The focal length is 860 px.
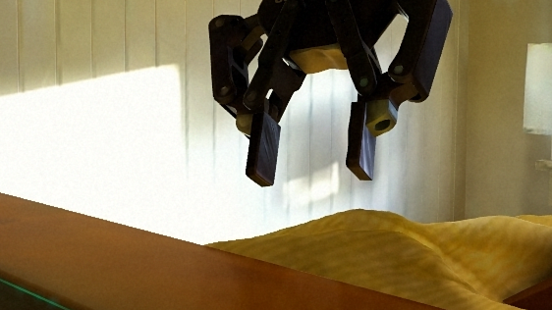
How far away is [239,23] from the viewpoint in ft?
1.63

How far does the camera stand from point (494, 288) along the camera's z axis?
0.66m

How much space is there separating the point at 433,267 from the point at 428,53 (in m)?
0.23

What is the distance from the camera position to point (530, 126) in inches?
88.01

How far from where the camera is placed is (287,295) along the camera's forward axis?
0.23m

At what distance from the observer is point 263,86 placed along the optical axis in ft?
1.54

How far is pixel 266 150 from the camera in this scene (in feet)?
1.52

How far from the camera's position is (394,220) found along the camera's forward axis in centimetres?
66.8

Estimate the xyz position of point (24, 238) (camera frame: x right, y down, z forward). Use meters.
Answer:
(-0.089, 0.030, 0.302)

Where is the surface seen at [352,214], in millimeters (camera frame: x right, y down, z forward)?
(59, 46, 666)

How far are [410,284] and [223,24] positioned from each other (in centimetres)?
23.8

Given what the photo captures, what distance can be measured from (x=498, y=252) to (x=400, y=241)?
0.08 meters

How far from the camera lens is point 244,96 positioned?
0.47 metres

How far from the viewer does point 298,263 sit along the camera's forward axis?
0.59 meters

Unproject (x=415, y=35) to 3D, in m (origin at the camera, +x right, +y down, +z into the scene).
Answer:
(0.071, -0.061, 0.439)
